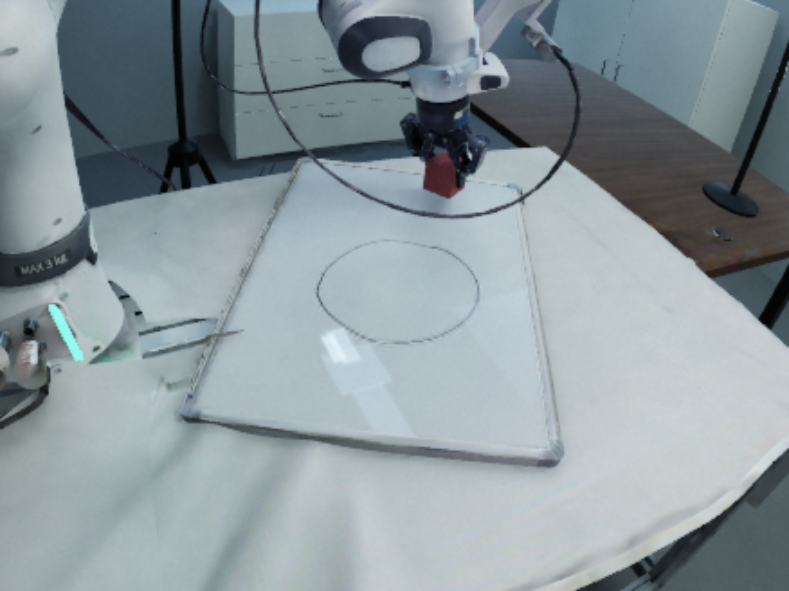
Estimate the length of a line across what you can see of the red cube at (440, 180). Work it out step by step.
True size ≈ 6.9 cm
Edge pixels: (428, 159), (451, 197)
Size in pixels = √((451 − 428)² + (197 − 159)²) = 44 px
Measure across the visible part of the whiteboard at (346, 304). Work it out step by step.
True size ≈ 39.4 cm
Edge pixels: (232, 289), (545, 331)
Size in pixels = √((545 − 232)² + (331 − 289)²) = 316 px
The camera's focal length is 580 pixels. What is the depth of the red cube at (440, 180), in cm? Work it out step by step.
Depth = focal length × true size ÷ size in pixels = 580 × 6.9 ÷ 44 = 91.0 cm
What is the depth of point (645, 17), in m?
2.198
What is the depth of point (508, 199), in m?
0.969
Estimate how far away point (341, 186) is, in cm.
92.7
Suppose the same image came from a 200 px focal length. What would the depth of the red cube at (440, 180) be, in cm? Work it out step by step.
Depth = focal length × true size ÷ size in pixels = 200 × 6.9 ÷ 44 = 31.4 cm
